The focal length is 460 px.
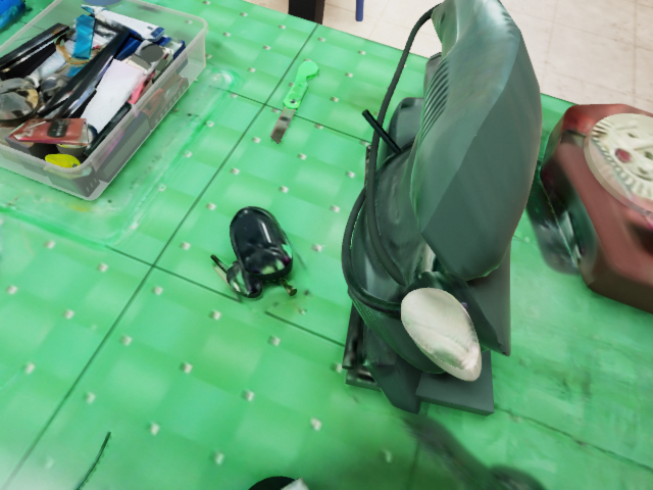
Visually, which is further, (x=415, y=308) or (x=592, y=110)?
(x=592, y=110)

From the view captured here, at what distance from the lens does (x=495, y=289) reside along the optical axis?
24.0 centimetres

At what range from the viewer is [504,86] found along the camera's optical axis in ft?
0.68

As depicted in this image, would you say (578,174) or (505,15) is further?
(578,174)

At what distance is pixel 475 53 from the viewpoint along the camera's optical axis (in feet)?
0.75

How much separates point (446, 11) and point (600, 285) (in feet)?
0.76

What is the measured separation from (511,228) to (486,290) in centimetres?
3.4

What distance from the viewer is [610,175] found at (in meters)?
0.38

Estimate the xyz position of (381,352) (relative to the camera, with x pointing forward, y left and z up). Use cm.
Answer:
(29.1, -3.4, -6.7)

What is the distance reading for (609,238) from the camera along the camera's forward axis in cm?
35.2

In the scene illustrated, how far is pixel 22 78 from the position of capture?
1.271 feet

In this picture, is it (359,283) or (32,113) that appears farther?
(32,113)

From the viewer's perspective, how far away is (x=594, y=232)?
1.181 ft

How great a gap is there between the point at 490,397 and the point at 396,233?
130mm

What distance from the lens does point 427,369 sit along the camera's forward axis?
11.23 inches

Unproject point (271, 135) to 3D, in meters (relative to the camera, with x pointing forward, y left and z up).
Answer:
(0.418, 0.050, 0.099)

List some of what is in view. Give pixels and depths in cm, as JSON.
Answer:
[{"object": "glossy black oval casing", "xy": [266, 237], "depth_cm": 34.0}]

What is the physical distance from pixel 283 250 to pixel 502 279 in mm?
153
